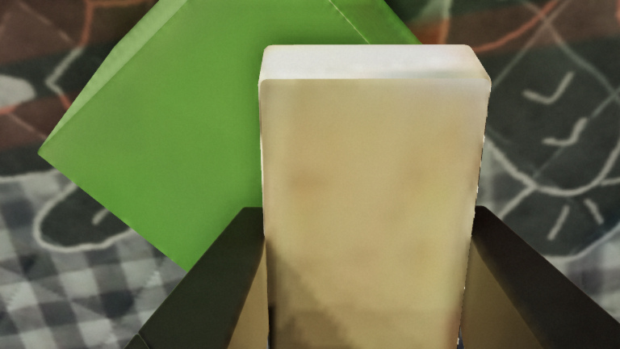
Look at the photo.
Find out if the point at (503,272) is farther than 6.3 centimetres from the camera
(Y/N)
Y.
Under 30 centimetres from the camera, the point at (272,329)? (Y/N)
Y.
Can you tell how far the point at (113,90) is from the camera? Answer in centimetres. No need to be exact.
I'd estimate 13 centimetres.
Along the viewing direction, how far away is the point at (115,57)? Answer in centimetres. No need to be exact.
The depth is 15 centimetres.
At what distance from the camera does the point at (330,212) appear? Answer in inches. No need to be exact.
4 inches or so.
